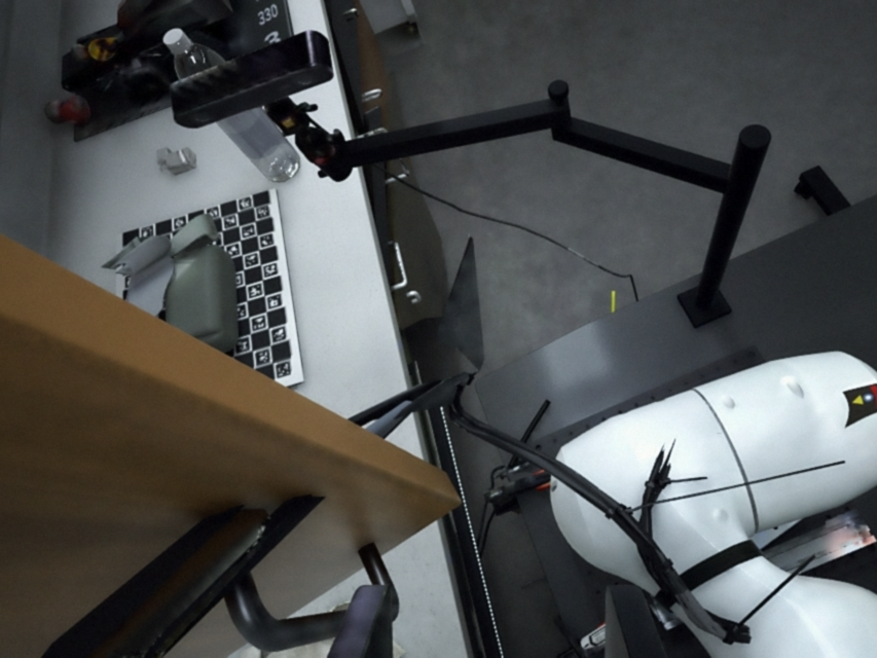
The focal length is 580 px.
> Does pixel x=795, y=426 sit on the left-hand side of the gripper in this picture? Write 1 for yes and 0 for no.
0
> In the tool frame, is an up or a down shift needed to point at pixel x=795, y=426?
down
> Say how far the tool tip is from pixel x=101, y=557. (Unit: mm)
96 millimetres
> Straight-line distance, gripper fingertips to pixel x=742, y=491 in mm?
302 millimetres
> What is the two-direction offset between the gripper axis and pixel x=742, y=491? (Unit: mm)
154 millimetres to the right, then 75 millimetres down
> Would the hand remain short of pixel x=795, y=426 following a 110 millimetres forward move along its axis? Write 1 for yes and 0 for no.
1
